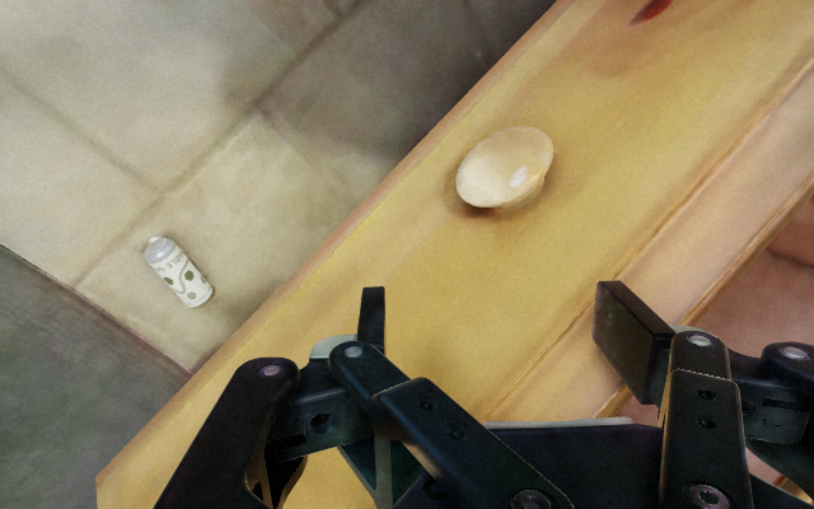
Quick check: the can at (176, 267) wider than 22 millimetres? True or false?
True.

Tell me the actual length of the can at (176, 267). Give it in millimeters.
About 96 millimetres.

